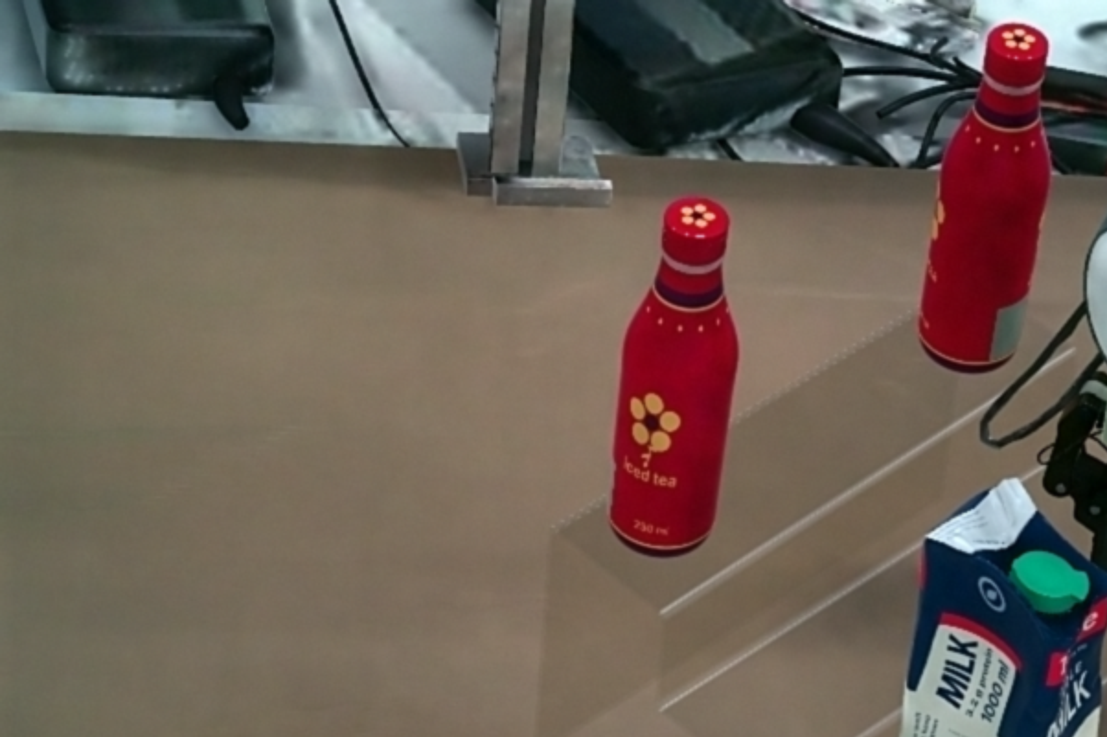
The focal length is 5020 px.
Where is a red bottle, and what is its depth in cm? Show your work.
Location: (688, 392)
Edges: (617, 395), (729, 411)
Size in the image = sqrt((729 - 617)^2 + (411 - 395)^2) = 113 px
True size: about 5.0 cm
Depth = focal length * true size / size in the image = 5020 * 5.0 / 113 = 222.1 cm
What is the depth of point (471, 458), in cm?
255.0
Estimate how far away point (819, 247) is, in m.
2.699
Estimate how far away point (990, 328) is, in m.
2.378
